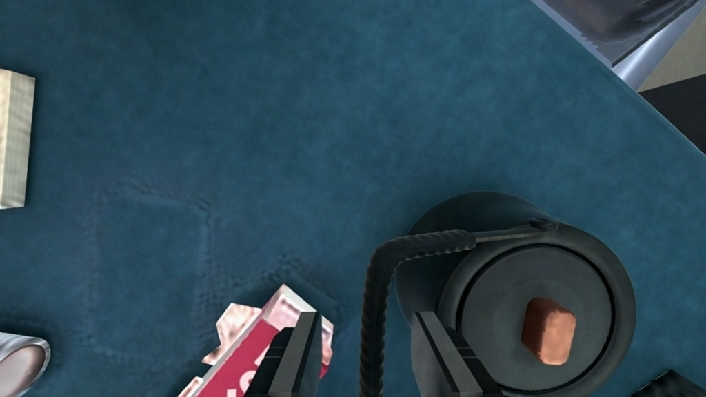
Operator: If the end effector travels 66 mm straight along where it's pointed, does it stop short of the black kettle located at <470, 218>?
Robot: No.
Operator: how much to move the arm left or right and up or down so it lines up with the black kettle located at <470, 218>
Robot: Move 47 mm right and 38 mm up.
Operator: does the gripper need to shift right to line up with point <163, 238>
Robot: No.
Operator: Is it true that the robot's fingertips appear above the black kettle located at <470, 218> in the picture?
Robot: No.
